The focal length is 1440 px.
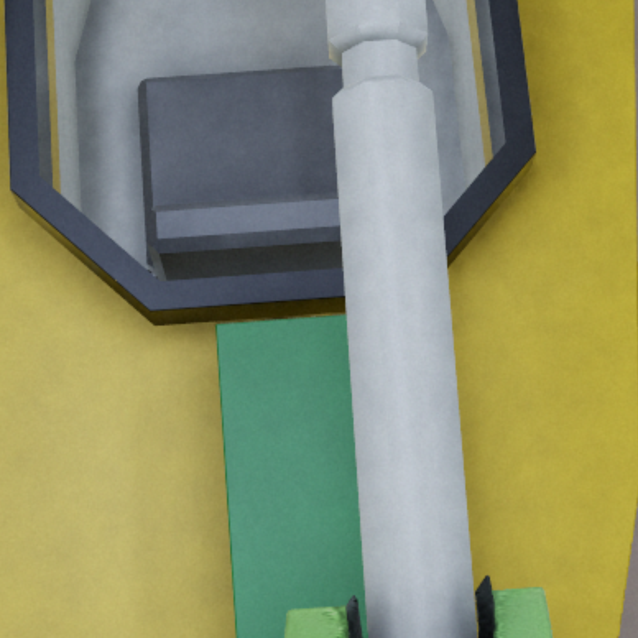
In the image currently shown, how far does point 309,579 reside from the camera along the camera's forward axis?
8.22 inches

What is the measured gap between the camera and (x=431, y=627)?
15.4 centimetres

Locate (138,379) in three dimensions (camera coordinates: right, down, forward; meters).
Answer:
(-0.030, 0.010, 0.239)

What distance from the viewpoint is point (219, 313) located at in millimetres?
238

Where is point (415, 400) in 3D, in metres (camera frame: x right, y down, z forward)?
(0.011, 0.009, 0.161)

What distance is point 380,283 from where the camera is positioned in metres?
0.16

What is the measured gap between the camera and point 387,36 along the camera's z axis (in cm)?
17.4

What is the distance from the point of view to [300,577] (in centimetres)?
20.9

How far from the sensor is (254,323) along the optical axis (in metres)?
0.22

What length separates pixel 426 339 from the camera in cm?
16.3

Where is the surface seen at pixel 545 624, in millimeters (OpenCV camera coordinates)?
(23, 31, 145)

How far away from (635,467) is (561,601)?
0.084 ft

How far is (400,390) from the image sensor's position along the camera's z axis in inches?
6.34

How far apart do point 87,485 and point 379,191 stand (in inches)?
3.56

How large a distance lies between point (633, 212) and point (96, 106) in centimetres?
11.5
